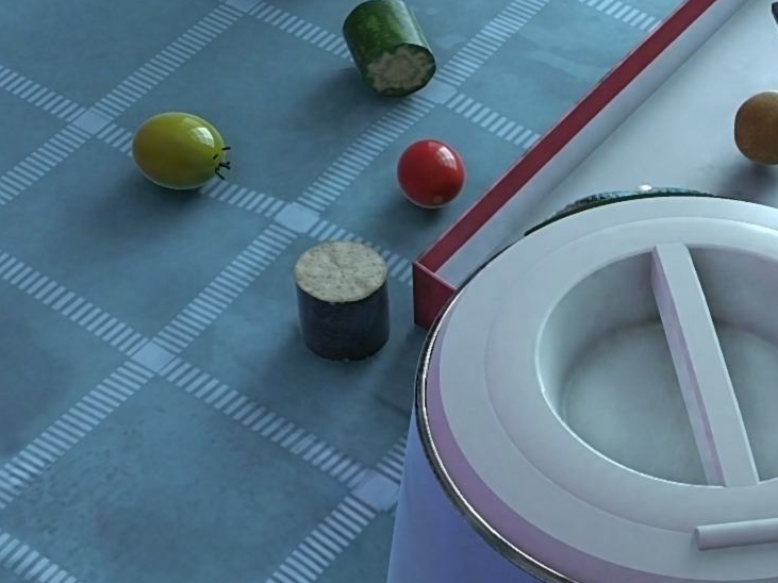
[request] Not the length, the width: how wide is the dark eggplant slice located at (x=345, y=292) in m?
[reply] My estimate is 0.03m.
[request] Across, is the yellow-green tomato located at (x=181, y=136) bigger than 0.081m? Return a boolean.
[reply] False
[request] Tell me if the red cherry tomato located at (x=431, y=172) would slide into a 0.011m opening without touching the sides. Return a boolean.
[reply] False
